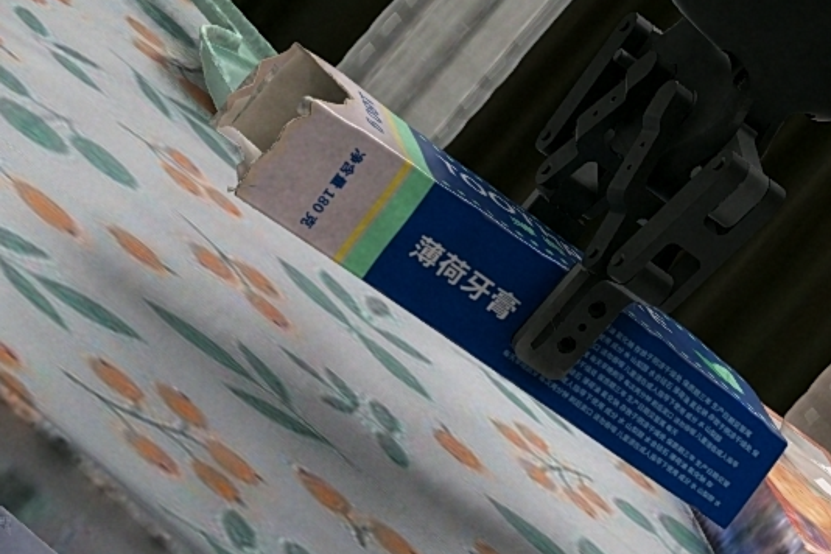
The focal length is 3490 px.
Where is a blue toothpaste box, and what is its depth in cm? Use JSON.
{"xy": [710, 434], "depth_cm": 120.8}
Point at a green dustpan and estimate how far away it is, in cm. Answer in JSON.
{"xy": [221, 61], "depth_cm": 148.9}
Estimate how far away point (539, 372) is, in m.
1.174
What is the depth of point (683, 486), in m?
1.211
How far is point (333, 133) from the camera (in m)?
1.131
